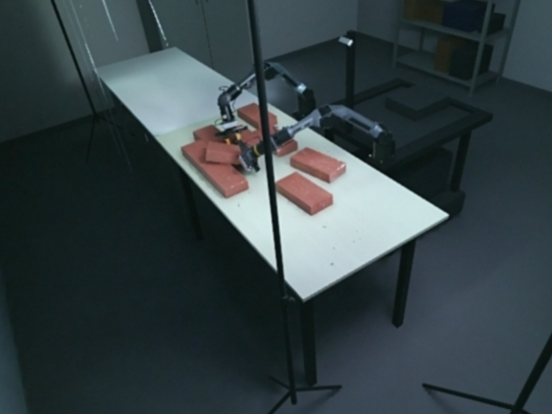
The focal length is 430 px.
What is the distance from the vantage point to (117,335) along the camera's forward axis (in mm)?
2284

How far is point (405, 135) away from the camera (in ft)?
7.21

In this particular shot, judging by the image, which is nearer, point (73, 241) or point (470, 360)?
point (470, 360)

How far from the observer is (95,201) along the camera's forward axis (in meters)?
3.25

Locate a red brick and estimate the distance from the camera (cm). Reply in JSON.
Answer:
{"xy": [194, 154], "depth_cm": 210.2}

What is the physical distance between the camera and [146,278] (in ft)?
8.49

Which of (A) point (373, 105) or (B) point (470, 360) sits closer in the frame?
(B) point (470, 360)

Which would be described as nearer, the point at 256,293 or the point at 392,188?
the point at 392,188

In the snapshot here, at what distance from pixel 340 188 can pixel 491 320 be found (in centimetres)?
106.8

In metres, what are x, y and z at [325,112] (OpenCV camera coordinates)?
(0.203, -0.391, 1.783)

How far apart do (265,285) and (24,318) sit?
1360mm

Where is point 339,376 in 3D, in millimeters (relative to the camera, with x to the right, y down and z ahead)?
(295, 782, 1996)

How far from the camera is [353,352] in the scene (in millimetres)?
2084

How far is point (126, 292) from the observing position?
2.51m

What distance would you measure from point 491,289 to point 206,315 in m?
1.54

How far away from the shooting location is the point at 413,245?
6.001 feet

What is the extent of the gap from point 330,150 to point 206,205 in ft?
4.17

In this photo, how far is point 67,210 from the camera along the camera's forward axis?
3.19 meters
